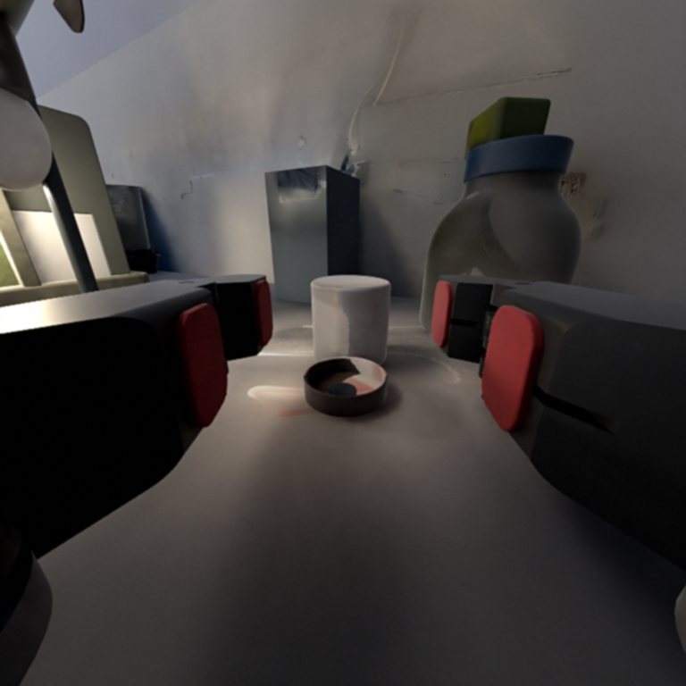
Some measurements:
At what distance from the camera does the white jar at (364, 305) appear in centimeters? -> 20.6 centimetres
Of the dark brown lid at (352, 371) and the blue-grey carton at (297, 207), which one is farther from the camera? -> the blue-grey carton
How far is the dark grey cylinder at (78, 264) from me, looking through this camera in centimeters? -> 36.0 centimetres
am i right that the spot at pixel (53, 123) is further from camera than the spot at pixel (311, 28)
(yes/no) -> no
